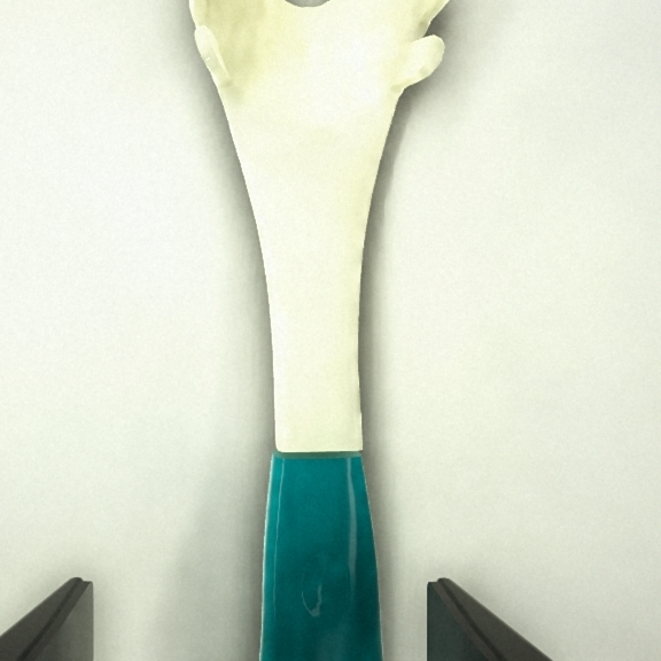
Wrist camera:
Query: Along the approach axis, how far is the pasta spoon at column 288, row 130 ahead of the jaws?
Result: The approach-axis offset between the TCP and the pasta spoon at column 288, row 130 is 1cm.
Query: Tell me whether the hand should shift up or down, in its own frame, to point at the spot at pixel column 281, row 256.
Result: To aim directly at the spot at pixel column 281, row 256, the end effector must shift, in its own frame, up.
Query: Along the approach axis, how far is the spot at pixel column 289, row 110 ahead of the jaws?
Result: The approach-axis offset between the TCP and the spot at pixel column 289, row 110 is 1cm.
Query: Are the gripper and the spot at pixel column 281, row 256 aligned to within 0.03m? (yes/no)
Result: No.
